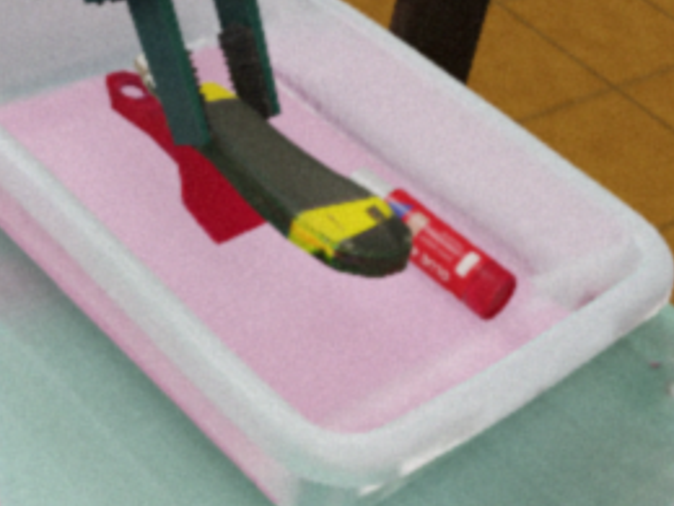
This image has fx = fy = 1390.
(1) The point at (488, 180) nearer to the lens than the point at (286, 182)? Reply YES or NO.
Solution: NO
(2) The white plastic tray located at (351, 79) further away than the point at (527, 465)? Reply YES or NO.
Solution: YES
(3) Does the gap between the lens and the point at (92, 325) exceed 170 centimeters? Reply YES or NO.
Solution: NO
